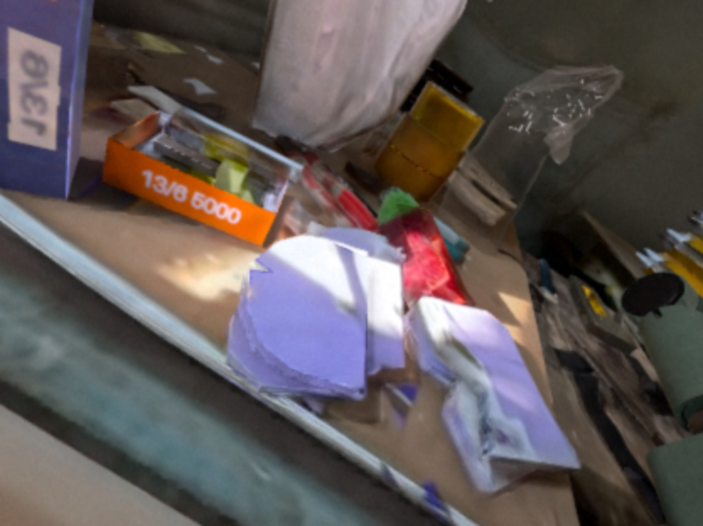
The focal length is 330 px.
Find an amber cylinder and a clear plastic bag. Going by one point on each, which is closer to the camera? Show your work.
Amber cylinder: pixel (423, 162), depth ≈ 40.8 cm
Clear plastic bag: pixel (508, 166), depth ≈ 33.2 cm
Comparison: 33.2 < 40.8
Answer: clear plastic bag
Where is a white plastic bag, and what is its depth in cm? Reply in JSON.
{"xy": [353, 64], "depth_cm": 32.0}
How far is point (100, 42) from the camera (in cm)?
23.3
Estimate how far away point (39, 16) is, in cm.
11.9
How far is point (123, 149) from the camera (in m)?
0.172
